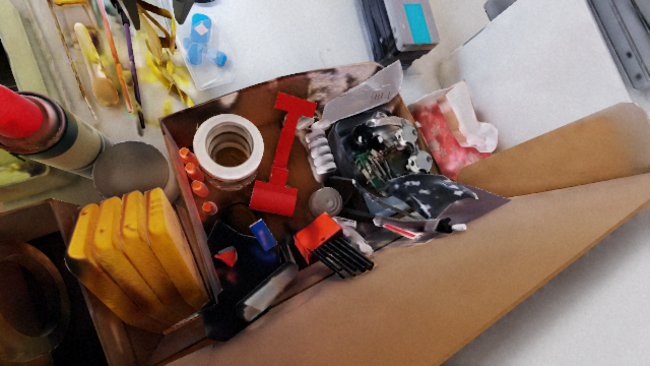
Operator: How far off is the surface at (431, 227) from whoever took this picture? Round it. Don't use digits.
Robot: twenty-eight centimetres
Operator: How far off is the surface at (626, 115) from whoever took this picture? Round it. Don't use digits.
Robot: twenty-two centimetres
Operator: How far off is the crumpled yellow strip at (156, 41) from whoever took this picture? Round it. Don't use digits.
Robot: thirty-three centimetres
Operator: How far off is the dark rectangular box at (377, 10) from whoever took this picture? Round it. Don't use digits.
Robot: forty-four centimetres
